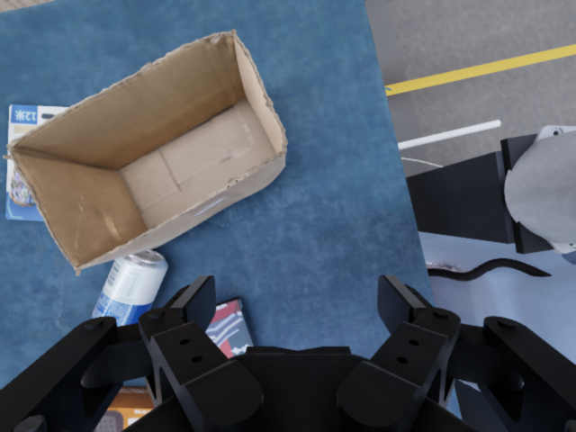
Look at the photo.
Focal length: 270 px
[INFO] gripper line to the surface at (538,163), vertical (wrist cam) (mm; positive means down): -75
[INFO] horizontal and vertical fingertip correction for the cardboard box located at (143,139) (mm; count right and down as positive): (-195, -104)
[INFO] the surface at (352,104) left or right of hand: right
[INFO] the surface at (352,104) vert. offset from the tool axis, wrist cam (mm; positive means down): -162
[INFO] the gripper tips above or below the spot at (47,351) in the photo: above
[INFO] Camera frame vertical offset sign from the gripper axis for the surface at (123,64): up
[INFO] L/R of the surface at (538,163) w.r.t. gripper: right
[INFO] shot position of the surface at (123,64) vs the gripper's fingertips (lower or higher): higher
